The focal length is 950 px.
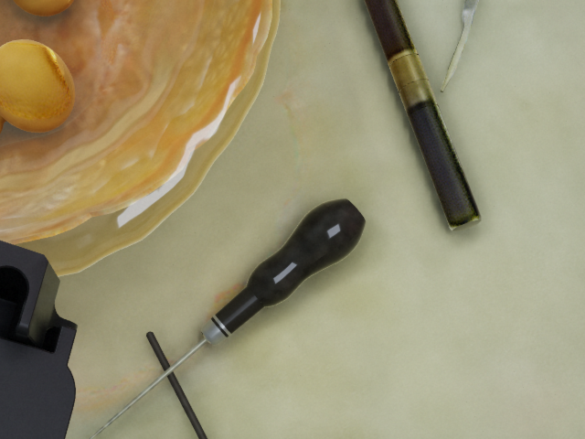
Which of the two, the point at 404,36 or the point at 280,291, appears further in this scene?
the point at 404,36

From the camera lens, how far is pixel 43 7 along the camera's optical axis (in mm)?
369

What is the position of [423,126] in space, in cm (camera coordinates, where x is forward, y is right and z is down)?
(36.6, 5.1, -3.6)

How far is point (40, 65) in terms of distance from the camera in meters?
0.348

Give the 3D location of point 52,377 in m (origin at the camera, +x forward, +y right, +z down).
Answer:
(0.215, -0.055, 0.036)

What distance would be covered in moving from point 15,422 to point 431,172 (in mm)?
204

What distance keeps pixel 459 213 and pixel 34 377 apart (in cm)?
19.3

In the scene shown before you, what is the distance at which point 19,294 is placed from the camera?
21.4 cm

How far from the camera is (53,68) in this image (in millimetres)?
351

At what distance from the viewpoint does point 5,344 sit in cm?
21.1

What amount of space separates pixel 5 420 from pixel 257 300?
0.151 meters

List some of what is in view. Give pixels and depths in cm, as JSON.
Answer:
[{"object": "thin needle file", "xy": [466, 12], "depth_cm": 38.7}, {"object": "gourd", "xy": [40, 92], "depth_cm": 34.6}, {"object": "thin dark rod", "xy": [172, 376], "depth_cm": 35.2}, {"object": "black handled awl", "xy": [273, 281], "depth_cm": 34.7}]

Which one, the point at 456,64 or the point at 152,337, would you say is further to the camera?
the point at 456,64

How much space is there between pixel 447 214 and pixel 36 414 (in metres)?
0.196

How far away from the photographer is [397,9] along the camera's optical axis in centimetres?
37.8

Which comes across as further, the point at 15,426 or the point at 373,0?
the point at 373,0

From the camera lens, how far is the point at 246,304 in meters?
0.349

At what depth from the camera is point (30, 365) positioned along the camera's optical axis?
0.213 metres
